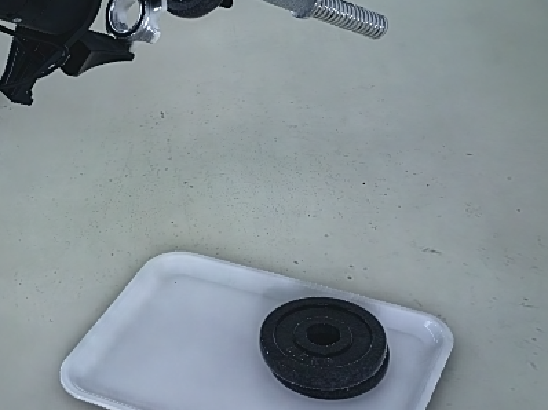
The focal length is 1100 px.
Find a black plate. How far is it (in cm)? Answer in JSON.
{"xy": [339, 365], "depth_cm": 79.9}
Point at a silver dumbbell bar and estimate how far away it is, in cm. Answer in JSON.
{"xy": [314, 3], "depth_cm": 97.9}
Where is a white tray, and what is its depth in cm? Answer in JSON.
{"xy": [142, 346], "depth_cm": 86.5}
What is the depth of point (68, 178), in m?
1.077
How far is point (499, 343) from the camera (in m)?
0.858
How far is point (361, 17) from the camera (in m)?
1.029
